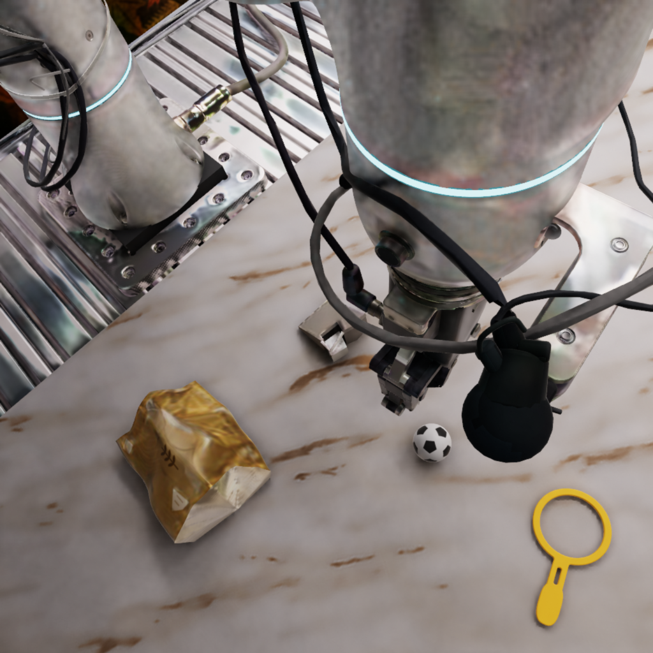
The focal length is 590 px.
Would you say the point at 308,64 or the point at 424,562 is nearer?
the point at 308,64

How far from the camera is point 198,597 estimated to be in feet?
1.700

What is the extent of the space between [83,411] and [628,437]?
534mm

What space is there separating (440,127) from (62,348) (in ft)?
2.005

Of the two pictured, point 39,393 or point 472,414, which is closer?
point 472,414

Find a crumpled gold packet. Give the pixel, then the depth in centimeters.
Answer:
[213, 465], 51.1 centimeters

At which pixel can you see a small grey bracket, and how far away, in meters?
[328, 318], 0.601 meters

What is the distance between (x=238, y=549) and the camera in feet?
1.741

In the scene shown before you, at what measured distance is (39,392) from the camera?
64.1cm

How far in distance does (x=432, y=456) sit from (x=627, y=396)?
18.9 cm

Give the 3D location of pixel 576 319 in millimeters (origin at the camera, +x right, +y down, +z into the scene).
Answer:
(81, -2, 190)

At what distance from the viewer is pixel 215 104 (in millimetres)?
716

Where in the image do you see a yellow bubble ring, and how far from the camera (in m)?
(550, 601), 0.467 m

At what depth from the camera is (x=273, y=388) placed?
59.6 centimetres

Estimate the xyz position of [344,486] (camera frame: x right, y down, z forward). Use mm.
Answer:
(16, 148, 540)

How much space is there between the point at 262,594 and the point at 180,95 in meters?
0.655

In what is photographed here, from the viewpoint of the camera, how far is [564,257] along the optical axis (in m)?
0.607

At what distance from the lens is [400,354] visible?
0.390m

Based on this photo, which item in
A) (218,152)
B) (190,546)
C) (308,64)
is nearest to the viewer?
(308,64)

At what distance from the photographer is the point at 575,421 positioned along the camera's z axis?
1.741ft
